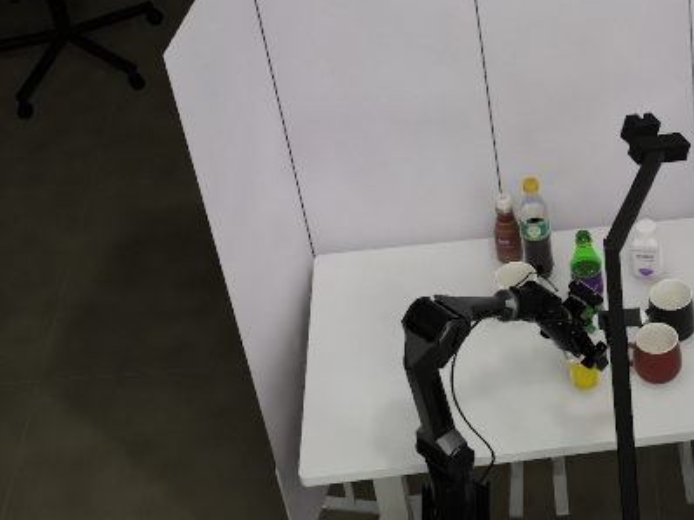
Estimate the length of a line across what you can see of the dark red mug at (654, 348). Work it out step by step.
Real size ≈ 11.3 cm
Opposite edges: (654, 323), (654, 383)
Size in pixels = 383 - 323 = 60 px
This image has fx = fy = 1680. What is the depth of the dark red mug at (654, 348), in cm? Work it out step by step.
Depth = focal length · real size / size in pixels = 1680 · 11.3 / 60 = 316.4 cm
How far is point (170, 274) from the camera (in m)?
4.757
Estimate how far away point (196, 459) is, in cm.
421.6
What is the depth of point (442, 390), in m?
2.843
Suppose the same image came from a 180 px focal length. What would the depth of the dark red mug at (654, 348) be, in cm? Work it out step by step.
Depth = focal length · real size / size in pixels = 180 · 11.3 / 60 = 33.9 cm
